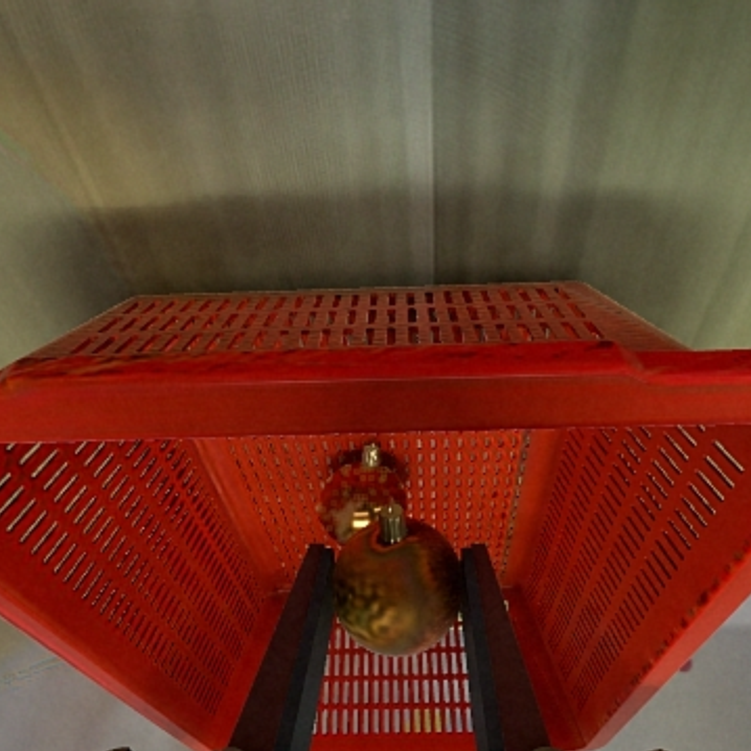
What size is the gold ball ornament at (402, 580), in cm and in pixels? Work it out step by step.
Actual size ≈ 3.7 cm
Edge pixels: (350, 635), (445, 536)
Size in the image = √((445 - 350)² + (635 - 536)²) = 137 px
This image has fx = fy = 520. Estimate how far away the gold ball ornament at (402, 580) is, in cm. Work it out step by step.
Depth = focal length × actual size / size in the image = 520 × 3.7 / 137 = 14.0 cm
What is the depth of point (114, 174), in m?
0.186
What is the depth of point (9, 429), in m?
0.118
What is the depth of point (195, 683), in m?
0.312
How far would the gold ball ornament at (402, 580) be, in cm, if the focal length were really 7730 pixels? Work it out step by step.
Depth = focal length × actual size / size in the image = 7730 × 3.7 / 137 = 208.8 cm
